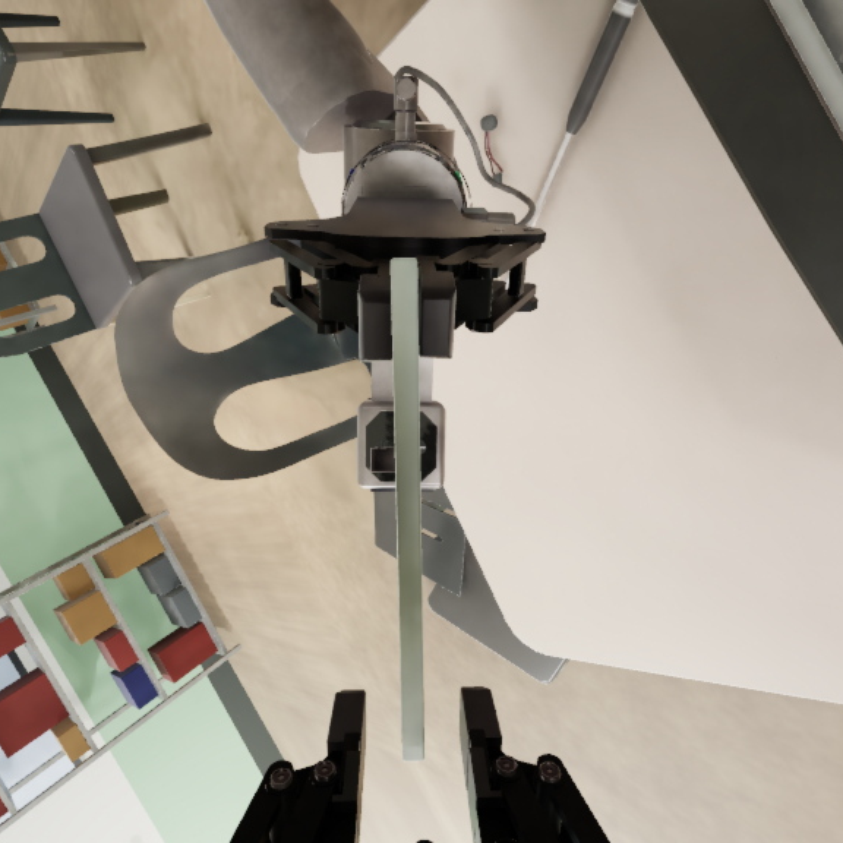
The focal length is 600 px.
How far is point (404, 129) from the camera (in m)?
0.279
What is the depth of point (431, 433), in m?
0.314
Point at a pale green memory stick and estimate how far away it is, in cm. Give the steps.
Position in the image: (410, 676)
Edge pixels: (404, 257), (411, 760)
Apparent size = sqrt((411 - 404)**2 + (760 - 257)**2) = 503 px
Real size ~ 12.8 cm
Depth = focal length * real size / apparent size = 600 * 12.8 / 503 = 15.3 cm
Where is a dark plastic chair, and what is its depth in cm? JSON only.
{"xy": [185, 432], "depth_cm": 101.5}
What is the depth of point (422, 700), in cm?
15.5
